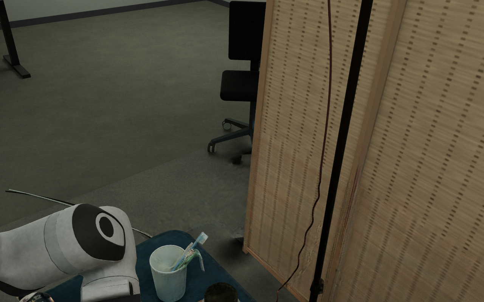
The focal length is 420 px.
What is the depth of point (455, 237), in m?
1.138
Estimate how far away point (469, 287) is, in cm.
114.7
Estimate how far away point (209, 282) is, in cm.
96.6
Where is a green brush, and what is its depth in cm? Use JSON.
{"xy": [180, 266], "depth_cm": 85.7}
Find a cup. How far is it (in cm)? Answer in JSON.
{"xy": [169, 258], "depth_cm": 93.4}
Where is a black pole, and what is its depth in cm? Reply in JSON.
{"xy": [352, 79], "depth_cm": 74.4}
